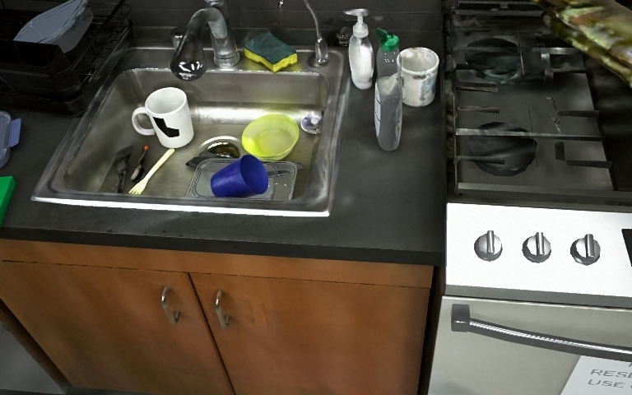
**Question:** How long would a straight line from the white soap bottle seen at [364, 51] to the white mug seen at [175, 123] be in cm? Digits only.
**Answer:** 43.1

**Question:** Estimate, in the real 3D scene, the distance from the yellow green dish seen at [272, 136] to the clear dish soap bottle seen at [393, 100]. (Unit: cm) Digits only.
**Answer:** 38.8

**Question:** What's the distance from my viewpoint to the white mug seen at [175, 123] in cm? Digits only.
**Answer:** 134.9

